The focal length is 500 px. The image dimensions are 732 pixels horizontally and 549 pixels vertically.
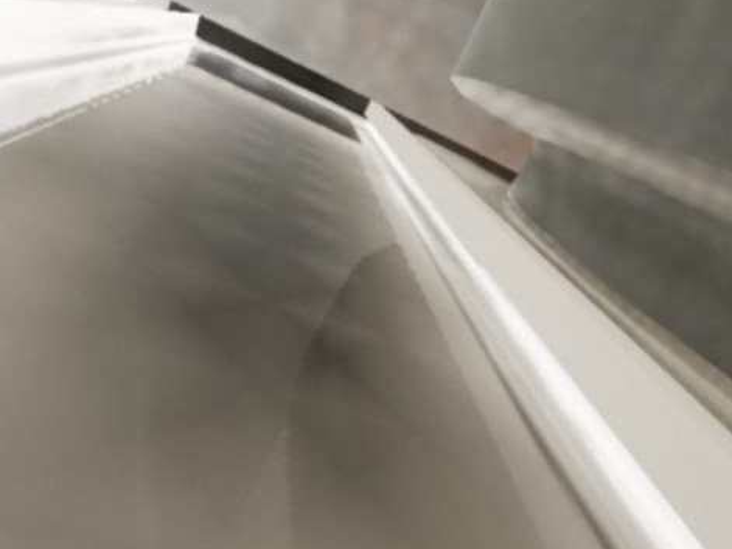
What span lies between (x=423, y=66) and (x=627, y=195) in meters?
0.340

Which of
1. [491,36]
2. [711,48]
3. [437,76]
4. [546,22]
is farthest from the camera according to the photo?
[437,76]

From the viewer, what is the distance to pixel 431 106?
20.22 inches

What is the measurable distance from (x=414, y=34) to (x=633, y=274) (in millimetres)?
373

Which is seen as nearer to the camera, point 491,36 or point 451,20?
point 491,36

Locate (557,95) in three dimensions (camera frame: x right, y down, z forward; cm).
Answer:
(5.5, -5.2, 14.5)

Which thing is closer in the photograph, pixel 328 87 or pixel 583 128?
pixel 583 128

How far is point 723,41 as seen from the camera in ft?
0.347

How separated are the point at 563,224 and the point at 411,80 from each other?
313 millimetres

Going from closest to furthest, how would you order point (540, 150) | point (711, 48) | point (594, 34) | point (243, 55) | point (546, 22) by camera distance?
1. point (711, 48)
2. point (594, 34)
3. point (546, 22)
4. point (540, 150)
5. point (243, 55)

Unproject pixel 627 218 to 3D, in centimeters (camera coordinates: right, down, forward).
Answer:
(10.6, -2.3, 20.4)

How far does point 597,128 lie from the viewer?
0.132m

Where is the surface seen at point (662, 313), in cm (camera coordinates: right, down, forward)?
(10.4, 1.4, 17.8)

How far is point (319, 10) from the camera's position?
46.0cm

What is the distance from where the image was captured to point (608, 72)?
130 millimetres

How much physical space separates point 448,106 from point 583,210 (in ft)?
1.049

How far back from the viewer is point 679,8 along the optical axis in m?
0.116

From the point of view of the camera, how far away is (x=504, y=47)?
0.184 meters

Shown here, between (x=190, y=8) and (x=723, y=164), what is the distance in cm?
46.7

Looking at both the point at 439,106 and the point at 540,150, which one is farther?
the point at 439,106

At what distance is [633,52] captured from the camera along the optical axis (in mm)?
125

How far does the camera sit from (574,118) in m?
0.140
